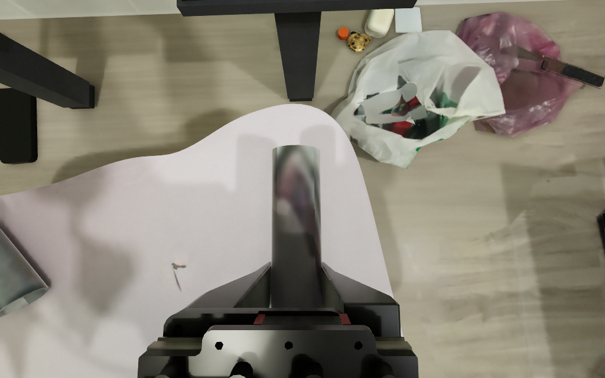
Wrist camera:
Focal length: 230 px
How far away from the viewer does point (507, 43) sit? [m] Roughly 0.450 m from the viewpoint.
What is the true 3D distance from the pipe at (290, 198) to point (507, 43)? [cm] roughly 58.0 cm
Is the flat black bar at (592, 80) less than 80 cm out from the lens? Yes
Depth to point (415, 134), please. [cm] About 44.4 cm.
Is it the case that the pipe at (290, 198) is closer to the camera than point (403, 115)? Yes
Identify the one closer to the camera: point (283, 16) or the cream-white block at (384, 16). Should be point (283, 16).
